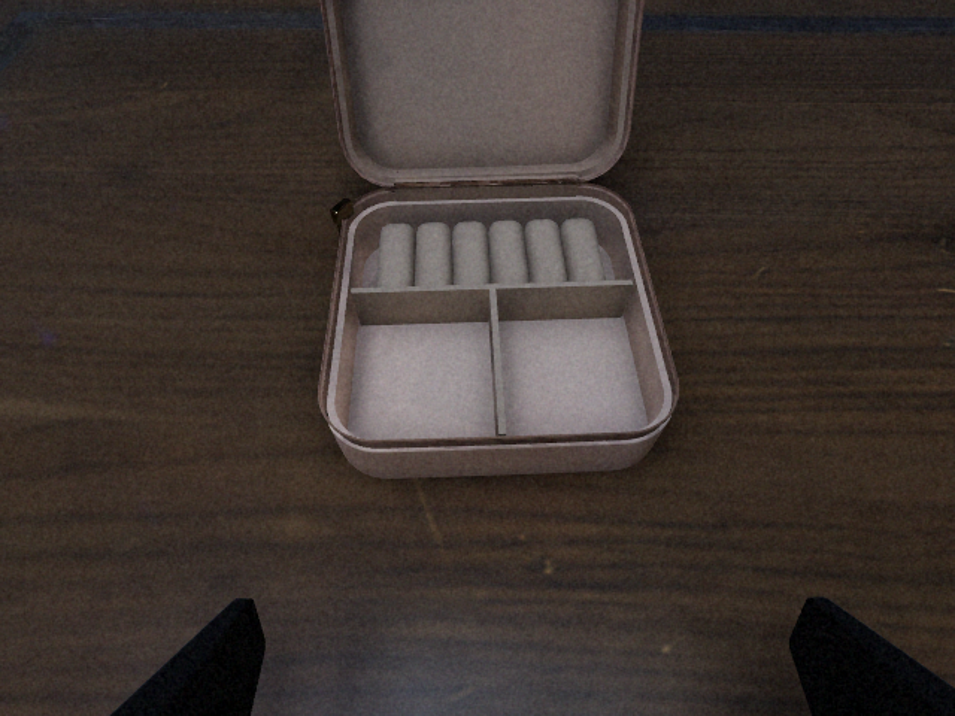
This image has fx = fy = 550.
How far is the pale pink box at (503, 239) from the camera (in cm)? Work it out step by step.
Actual size ≈ 10.1 cm
Endpoints: (340, 239), (640, 239)
Apparent size = 640 - 340 = 300 px
Distance = focal length · actual size / apparent size = 550 · 10.1 / 300 = 18.5 cm
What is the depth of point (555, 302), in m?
0.180
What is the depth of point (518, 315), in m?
0.185
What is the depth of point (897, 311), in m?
0.194
